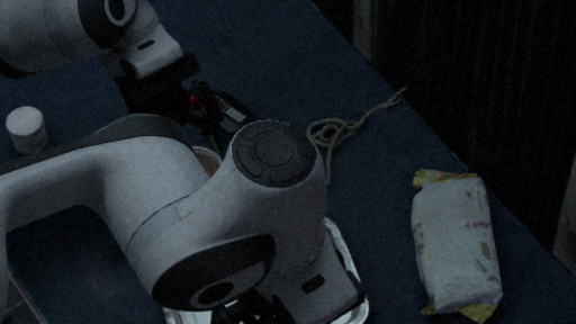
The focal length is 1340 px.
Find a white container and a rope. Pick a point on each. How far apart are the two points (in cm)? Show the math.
White container: at (32, 135), depth ≈ 184.8 cm
Rope: at (309, 127), depth ≈ 188.4 cm
Gap in the image plane ≈ 38.5 cm
Depth gap = 188.4 − 184.8 = 3.6 cm
Total distance = √(gap in the image plane² + depth gap²) = √(38.5² + 3.6²) = 38.7 cm
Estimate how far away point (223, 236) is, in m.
1.08
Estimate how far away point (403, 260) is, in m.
1.76
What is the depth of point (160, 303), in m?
1.11
